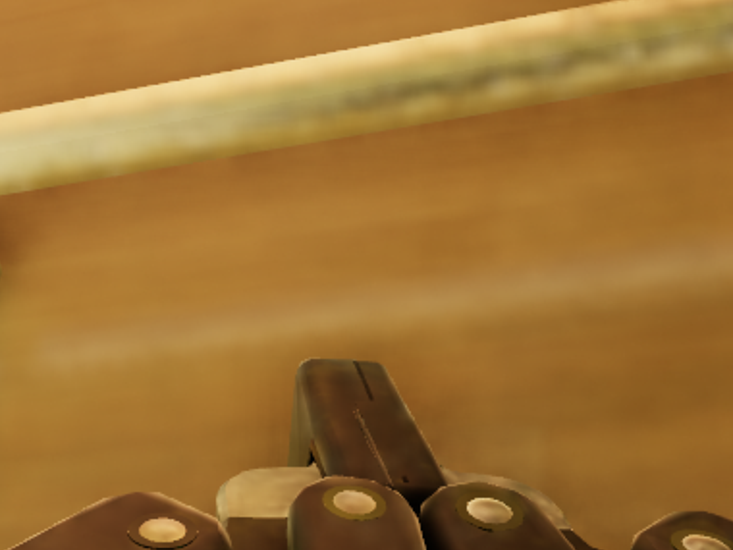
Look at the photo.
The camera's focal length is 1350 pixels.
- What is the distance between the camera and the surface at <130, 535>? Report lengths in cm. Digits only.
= 11.5
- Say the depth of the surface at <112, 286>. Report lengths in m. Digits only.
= 0.211
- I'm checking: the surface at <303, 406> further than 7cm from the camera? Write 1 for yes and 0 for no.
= 1
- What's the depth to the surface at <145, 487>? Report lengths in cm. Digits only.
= 18.6
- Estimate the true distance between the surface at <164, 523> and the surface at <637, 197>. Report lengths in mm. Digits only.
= 112
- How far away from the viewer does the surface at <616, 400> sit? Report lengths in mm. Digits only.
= 185
